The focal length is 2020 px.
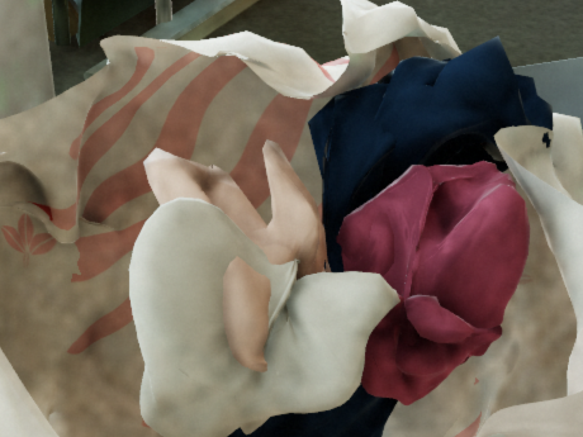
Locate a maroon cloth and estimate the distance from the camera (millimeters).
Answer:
[415, 236], 819 millimeters

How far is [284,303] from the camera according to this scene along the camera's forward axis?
776 mm

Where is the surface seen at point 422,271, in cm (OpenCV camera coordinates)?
(5.3, 2.1, 81.0)

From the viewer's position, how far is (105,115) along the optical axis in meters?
0.911

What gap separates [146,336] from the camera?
74.0 centimetres

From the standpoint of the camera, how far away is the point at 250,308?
75.8cm

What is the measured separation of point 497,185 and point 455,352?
0.229 ft

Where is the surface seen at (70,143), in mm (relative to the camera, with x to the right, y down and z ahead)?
(-95, -32, 878)

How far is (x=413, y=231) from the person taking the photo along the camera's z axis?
0.822m

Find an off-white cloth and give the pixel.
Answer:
(169,314)

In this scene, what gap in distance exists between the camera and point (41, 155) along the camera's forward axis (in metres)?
0.865

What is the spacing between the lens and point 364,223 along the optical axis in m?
0.835

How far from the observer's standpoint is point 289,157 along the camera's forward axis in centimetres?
94.0

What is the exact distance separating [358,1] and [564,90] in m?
0.360

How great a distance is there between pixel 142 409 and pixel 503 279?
0.513 feet
